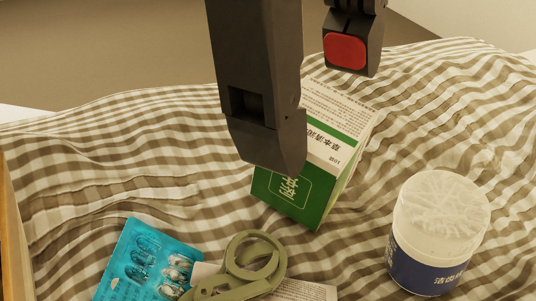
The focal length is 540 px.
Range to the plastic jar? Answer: Approx. 362 mm
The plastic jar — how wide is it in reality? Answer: Approx. 59 mm
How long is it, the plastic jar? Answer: Approx. 96 mm
